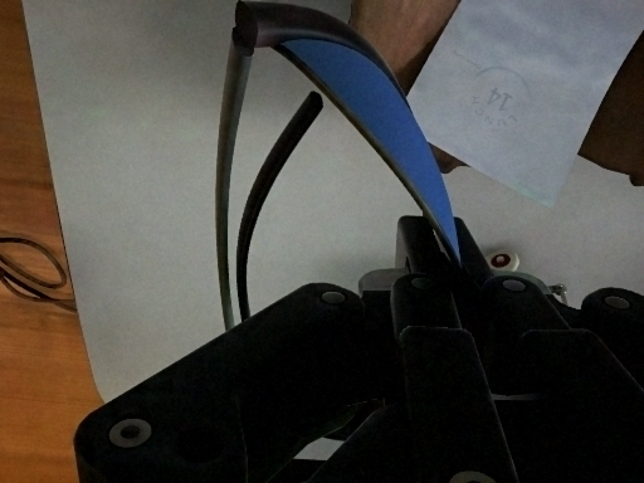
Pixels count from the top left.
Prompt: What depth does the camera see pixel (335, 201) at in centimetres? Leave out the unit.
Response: 38.0

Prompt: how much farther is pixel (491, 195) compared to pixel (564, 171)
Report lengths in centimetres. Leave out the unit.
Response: 10.2

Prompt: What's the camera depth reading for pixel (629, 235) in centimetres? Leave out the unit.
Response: 39.7

